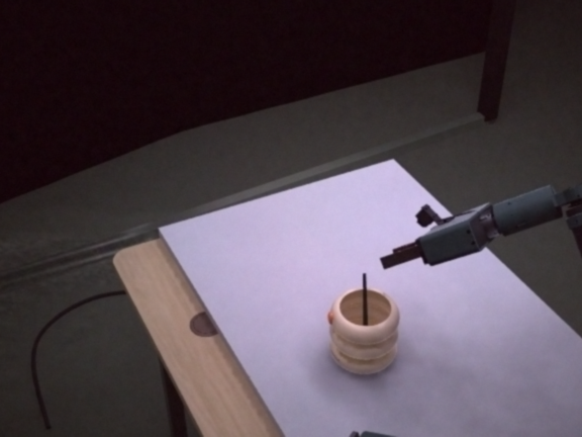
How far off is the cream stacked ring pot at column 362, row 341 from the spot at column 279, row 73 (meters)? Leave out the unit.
1.96
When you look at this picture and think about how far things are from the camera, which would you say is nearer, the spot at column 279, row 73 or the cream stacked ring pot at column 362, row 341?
cream stacked ring pot at column 362, row 341
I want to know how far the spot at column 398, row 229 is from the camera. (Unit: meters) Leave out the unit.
1.55
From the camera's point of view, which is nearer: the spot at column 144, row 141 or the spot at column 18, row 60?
spot at column 18, row 60
